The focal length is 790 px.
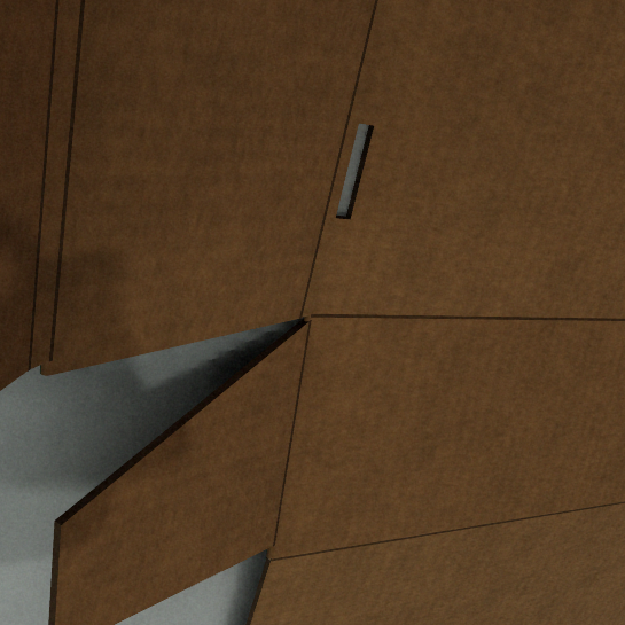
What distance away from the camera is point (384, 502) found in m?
0.257

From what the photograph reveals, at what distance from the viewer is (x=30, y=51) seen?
12.8cm

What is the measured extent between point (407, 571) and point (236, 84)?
18.6cm

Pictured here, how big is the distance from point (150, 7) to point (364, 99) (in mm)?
67

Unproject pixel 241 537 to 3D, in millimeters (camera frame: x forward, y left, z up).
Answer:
(226, 20, -65)

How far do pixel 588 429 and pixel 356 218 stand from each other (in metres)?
0.142

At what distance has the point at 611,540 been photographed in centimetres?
33.5

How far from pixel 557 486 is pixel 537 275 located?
9.2 cm

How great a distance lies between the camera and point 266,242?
7.72 inches

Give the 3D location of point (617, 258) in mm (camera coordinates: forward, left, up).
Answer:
(267, -104, 18)

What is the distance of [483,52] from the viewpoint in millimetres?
208

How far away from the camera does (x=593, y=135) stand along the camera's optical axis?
23.7 centimetres

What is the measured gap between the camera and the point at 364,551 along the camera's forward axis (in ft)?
0.854

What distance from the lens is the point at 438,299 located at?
240 mm

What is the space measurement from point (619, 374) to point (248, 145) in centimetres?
18.4

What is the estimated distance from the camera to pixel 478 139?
219 millimetres

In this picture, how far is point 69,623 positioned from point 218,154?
0.113m

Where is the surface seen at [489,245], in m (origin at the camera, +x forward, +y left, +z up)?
(0.239, -0.054, 0.020)
